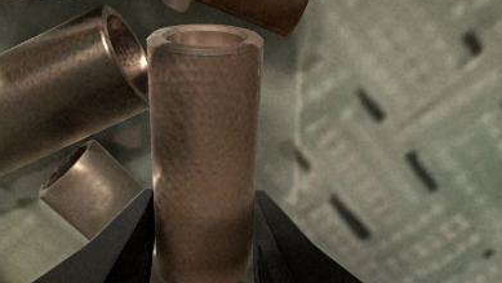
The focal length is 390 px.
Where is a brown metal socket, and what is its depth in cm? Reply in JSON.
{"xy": [212, 63], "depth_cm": 8.1}
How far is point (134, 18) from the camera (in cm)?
14.7
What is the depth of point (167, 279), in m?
0.106
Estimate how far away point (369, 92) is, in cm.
15.4
